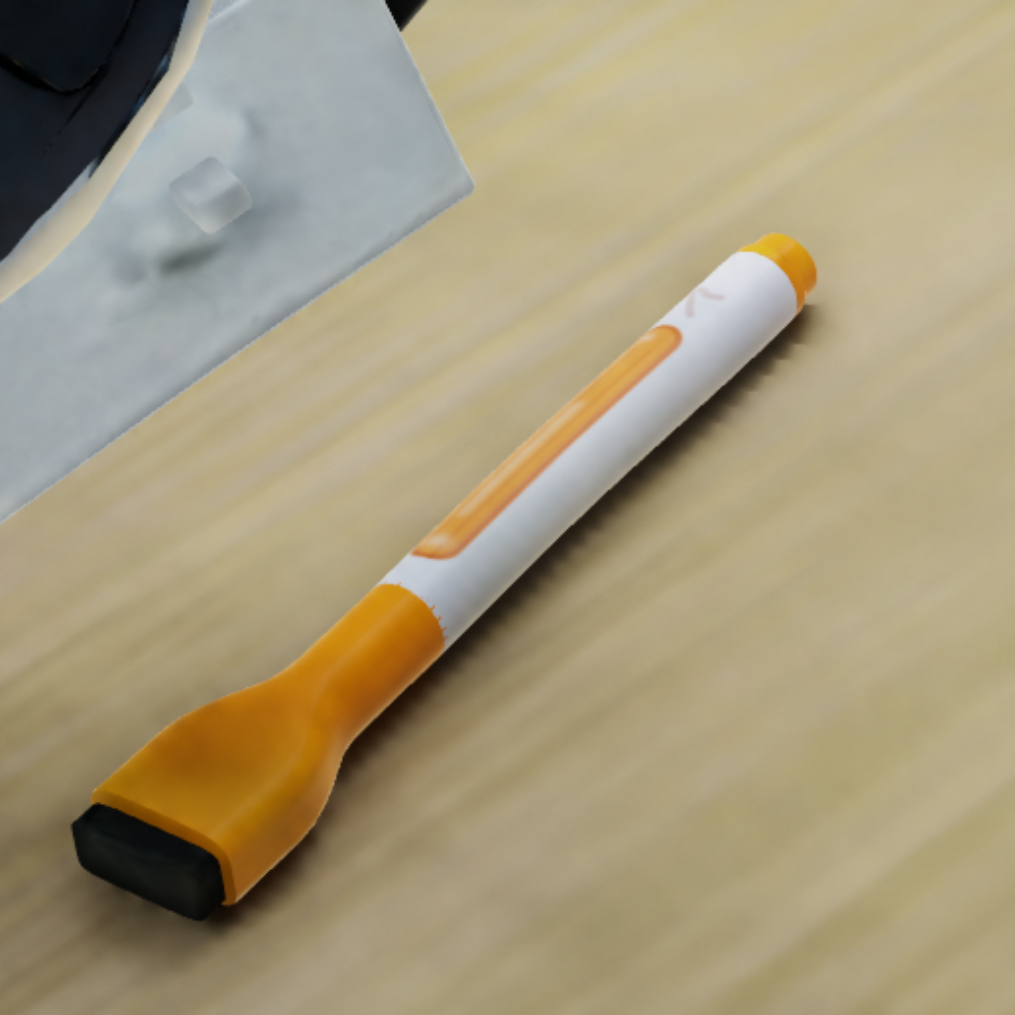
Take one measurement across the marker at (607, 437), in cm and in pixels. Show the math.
Actual size ~ 1.0 cm
Endpoints: (571, 399), (634, 465)
Size in the image = sqrt((634 - 571)**2 + (465 - 399)**2) = 91 px
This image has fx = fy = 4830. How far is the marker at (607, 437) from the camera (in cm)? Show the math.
Depth = focal length * actual size / size in the image = 4830 * 1.0 / 91 = 53.1 cm
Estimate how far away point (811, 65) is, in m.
0.607
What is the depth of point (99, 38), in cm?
29.7
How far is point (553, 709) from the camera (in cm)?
52.1
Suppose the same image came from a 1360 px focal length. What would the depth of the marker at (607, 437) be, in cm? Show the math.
Depth = focal length * actual size / size in the image = 1360 * 1.0 / 91 = 14.9 cm
